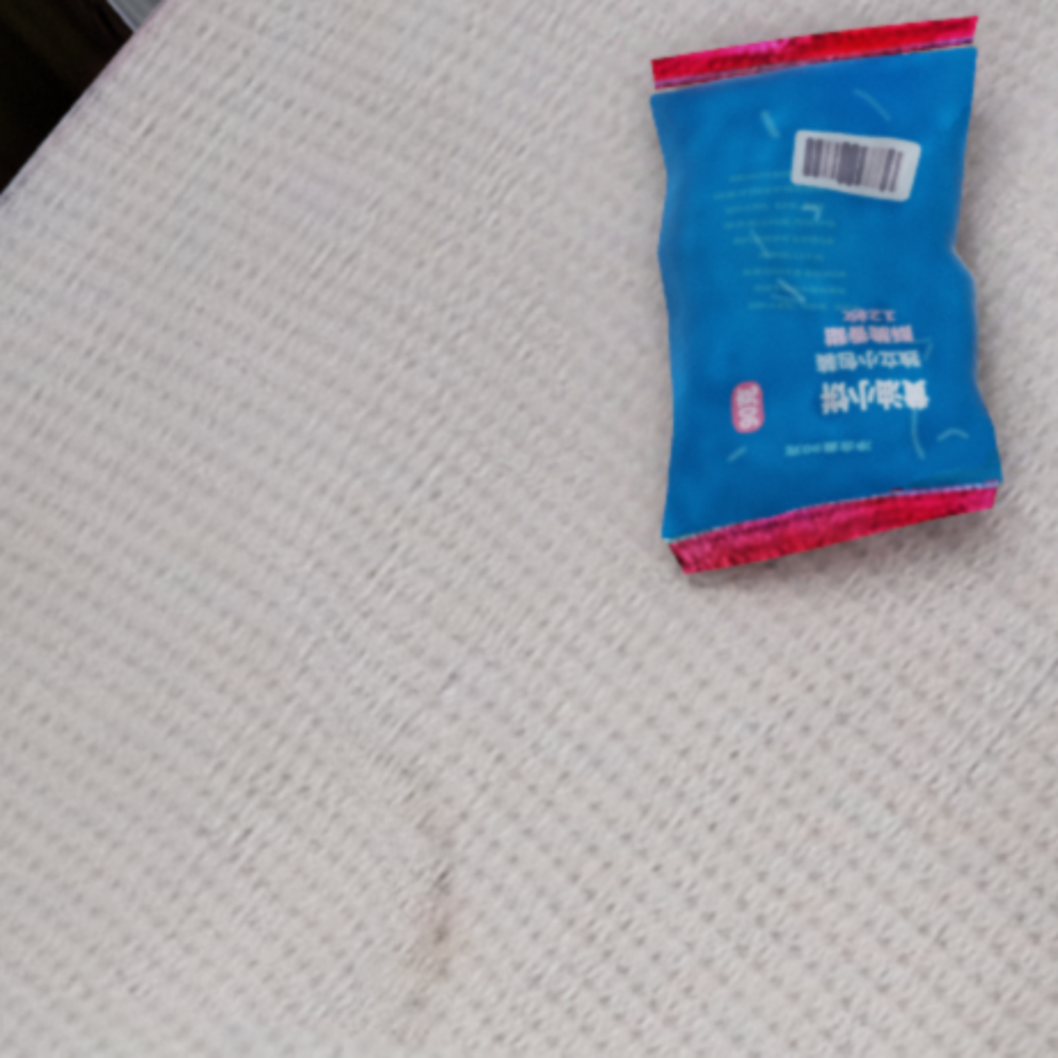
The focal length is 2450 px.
(1) Estimate the physical length of the blue packet from the picture. Answer in centimetres. Roughly is fine. Just the number.
Solution: 19
(2) How wide is the blue packet, for grasping purposes? Answer in centimetres. Roughly is fine. Just the number.
Solution: 11
(3) Along the viewing direction, how far away is the blue packet? Answer in centimetres. Roughly is fine. Just the number.
Solution: 84
